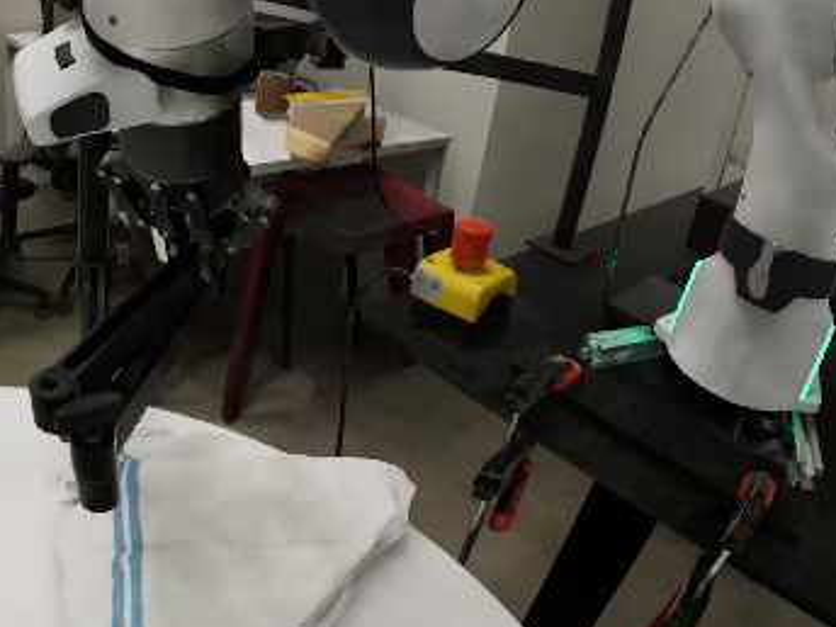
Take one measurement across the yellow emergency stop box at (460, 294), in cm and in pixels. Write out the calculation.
Real span ≈ 6.9 cm
Edges: (441, 334), (473, 270)
Span in pixels = √((473 − 441)² + (334 − 270)²) = 72 px
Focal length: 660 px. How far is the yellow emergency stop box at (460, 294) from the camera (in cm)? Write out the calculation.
Depth = focal length × real span ÷ span in pixels = 660 × 6.9 ÷ 72 = 63.2 cm
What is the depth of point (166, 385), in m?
1.750
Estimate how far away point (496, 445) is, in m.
1.715
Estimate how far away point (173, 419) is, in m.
0.647
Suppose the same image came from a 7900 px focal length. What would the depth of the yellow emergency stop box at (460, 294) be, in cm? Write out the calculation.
Depth = focal length × real span ÷ span in pixels = 7900 × 6.9 ÷ 72 = 757.1 cm
